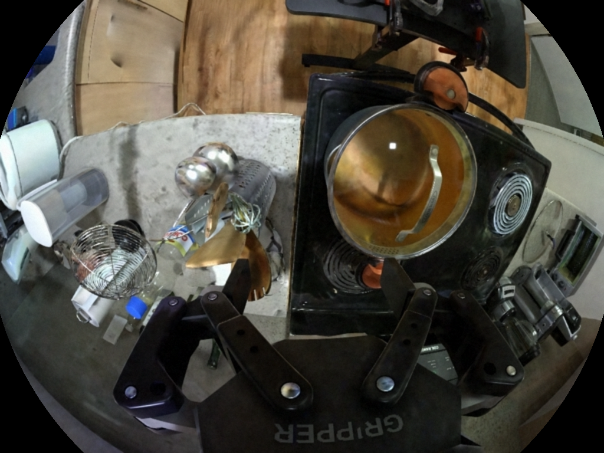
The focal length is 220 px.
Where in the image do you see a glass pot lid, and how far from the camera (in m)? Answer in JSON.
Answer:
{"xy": [393, 187], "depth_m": 0.237}

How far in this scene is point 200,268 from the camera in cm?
52.7

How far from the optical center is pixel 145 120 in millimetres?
738

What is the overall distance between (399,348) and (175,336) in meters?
0.097

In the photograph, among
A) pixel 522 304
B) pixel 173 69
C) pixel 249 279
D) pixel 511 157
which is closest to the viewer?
pixel 249 279

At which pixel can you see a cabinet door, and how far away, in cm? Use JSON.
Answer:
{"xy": [153, 52], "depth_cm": 61.0}

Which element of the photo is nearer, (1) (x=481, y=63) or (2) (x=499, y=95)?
(1) (x=481, y=63)

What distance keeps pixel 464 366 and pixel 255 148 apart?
450mm

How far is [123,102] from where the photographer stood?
22.20 inches

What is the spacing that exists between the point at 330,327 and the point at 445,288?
383 mm

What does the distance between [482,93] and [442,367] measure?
1.669 m

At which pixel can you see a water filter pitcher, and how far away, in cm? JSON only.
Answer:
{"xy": [76, 203], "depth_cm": 33.2}

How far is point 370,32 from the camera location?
33.47 inches

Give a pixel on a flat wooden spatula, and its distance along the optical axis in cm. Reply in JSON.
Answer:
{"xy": [223, 243], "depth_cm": 24.0}

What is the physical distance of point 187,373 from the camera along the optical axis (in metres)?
0.459

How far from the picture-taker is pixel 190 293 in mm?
654

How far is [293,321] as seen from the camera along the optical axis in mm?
550

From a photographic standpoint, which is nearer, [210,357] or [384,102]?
[384,102]

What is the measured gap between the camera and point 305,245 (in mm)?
477

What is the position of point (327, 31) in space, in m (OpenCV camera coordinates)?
(0.145, -1.100, 0.867)

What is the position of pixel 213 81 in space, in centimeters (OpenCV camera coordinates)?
(-53.2, -86.8, 102.1)

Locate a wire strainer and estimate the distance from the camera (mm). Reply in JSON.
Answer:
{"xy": [125, 296], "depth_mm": 250}
